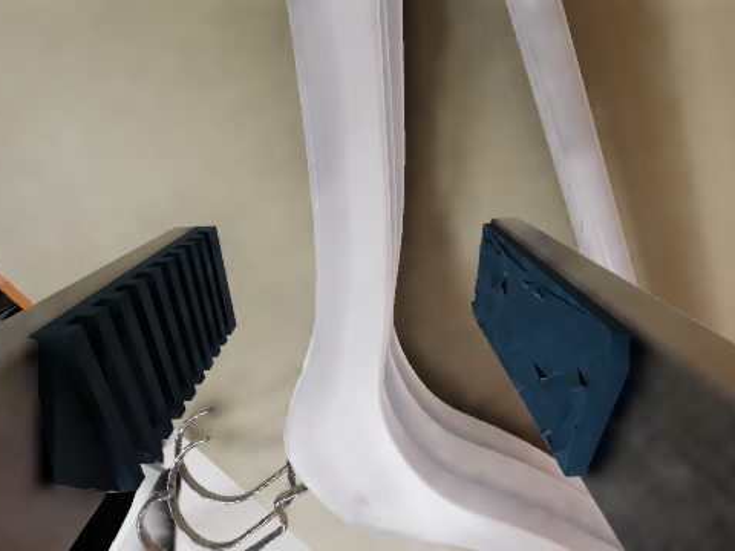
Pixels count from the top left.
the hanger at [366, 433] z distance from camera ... 13.5 cm.
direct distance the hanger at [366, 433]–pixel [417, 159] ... 11.0 cm.
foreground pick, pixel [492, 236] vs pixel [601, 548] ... Pixel [492, 236].
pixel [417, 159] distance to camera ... 14.3 cm.
